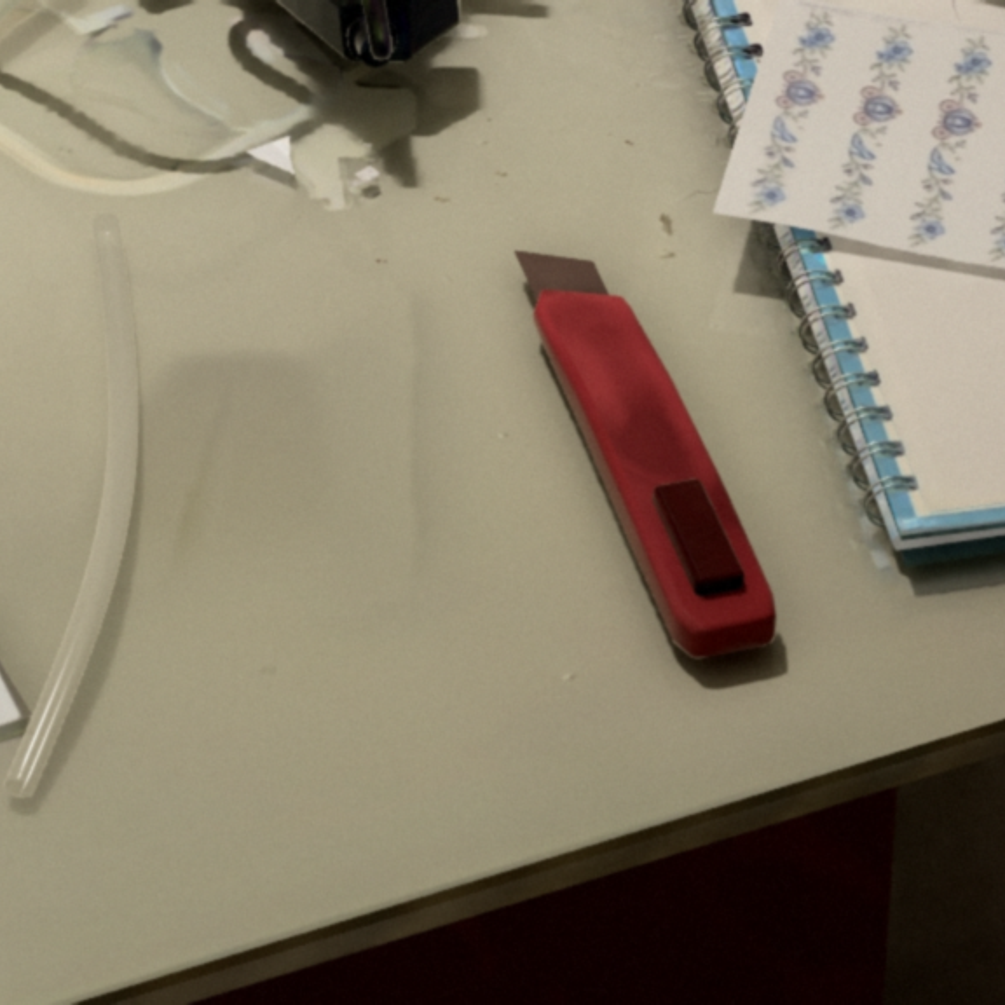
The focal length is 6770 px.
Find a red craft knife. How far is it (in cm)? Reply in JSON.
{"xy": [602, 363], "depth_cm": 166.8}
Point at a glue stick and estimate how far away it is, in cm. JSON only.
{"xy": [116, 328], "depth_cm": 168.0}
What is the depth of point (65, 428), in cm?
166.6
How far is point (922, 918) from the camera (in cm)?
260.3
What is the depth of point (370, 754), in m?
1.59
